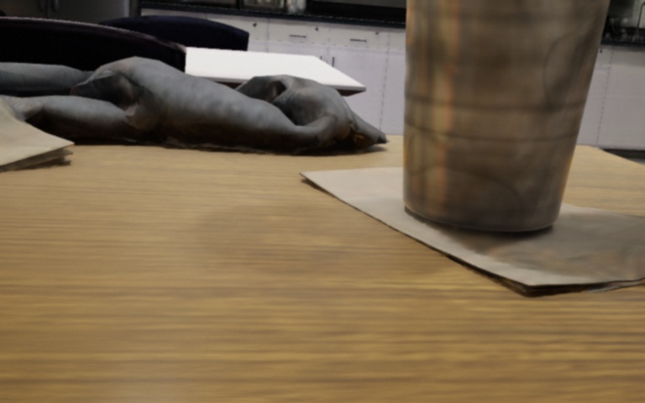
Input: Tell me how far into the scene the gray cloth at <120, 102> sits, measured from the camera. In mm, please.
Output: 428mm
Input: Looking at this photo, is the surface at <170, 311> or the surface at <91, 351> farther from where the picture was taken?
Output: The surface at <170, 311>
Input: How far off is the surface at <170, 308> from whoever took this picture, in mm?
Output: 194mm
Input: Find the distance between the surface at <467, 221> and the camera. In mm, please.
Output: 285mm
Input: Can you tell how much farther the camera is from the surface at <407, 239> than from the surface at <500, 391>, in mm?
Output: 111mm
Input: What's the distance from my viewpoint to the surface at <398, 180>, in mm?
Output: 366mm
